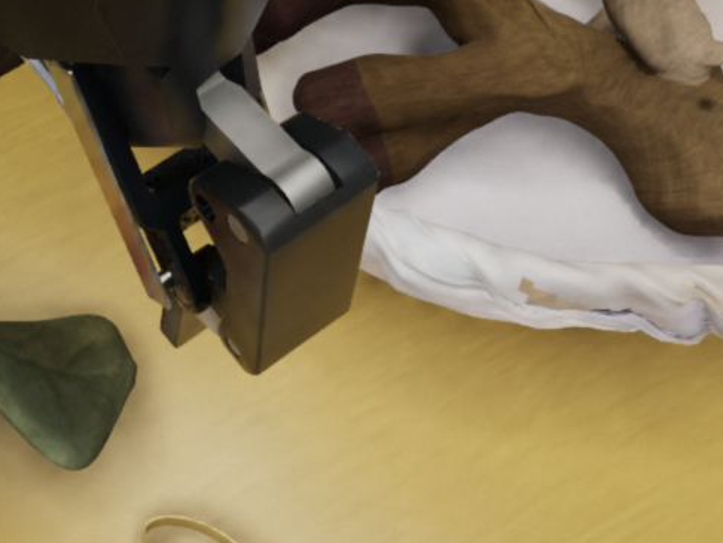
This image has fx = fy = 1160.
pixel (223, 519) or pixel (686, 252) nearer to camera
pixel (223, 519)

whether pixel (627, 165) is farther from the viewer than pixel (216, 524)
yes

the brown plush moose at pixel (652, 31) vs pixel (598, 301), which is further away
brown plush moose at pixel (652, 31)

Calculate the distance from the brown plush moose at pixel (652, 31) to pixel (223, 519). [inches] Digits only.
9.8

